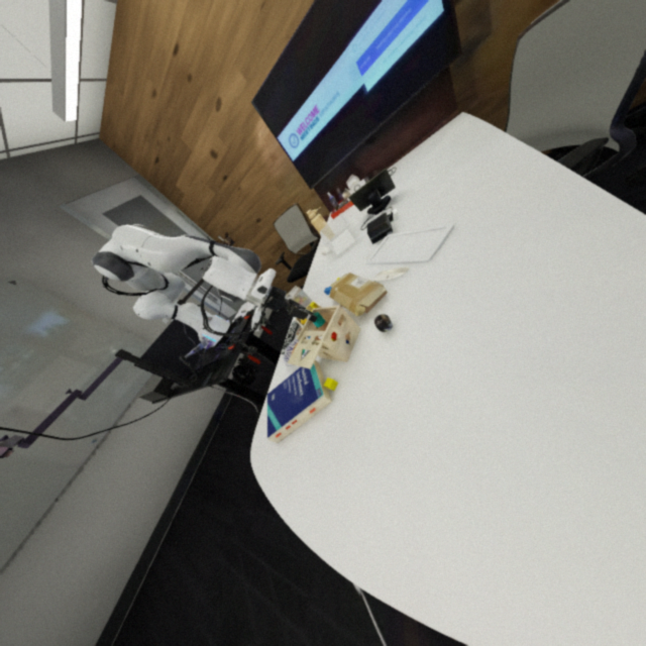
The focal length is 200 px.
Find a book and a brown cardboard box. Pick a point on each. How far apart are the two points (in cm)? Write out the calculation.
Book: at (290, 405), depth ≈ 65.8 cm
Brown cardboard box: at (358, 289), depth ≈ 79.9 cm
Difference in the image plane ≈ 48.6 cm
Depth difference = 79.9 - 65.8 = 14.1 cm
Total distance = √(difference in the image plane² + depth difference²) = √(48.6² + 14.1²) = 50.6 cm
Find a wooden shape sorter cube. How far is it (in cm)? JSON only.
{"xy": [334, 322], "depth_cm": 63.7}
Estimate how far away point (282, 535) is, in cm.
119.5
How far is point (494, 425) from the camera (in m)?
0.359
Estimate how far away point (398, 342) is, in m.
0.594
